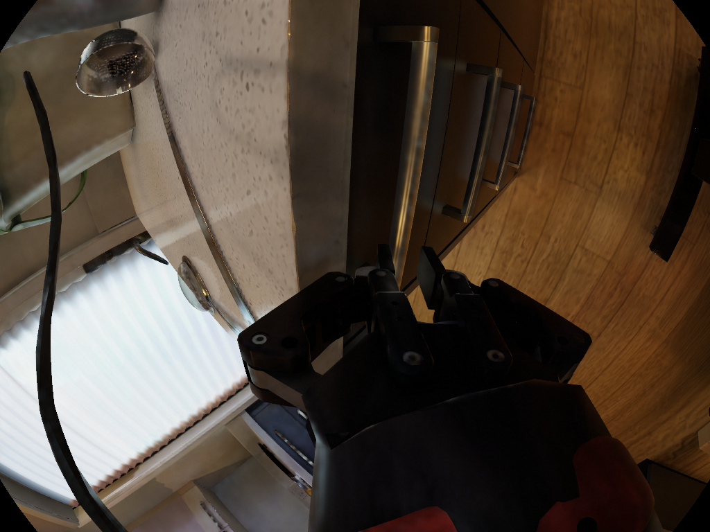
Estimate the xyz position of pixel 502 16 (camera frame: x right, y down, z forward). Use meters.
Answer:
(0.184, -0.312, 0.224)

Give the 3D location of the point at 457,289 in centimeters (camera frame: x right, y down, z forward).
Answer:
(4.4, 1.0, 11.6)

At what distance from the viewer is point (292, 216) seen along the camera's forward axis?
0.111m

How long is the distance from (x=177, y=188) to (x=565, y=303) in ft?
3.810

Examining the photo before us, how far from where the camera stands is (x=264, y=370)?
8.3 centimetres

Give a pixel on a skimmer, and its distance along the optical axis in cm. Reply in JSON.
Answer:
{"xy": [193, 292], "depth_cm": 26.8}

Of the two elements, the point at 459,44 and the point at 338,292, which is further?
the point at 459,44

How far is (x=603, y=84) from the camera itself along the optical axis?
1.543ft

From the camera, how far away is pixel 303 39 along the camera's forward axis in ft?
0.241

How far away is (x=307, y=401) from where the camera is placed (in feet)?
0.232

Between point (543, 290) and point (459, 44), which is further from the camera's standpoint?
point (543, 290)

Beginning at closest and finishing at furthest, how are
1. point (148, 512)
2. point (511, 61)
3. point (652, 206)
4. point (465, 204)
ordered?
point (465, 204) → point (511, 61) → point (652, 206) → point (148, 512)

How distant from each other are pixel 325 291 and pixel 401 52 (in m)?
0.149

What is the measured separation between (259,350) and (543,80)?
3.190ft

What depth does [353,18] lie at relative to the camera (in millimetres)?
82

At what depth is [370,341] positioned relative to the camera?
9.0cm

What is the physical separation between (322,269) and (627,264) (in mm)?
1043

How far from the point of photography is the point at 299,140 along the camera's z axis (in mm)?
96

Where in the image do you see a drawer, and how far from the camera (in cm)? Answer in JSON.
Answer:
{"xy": [451, 189], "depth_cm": 31.0}
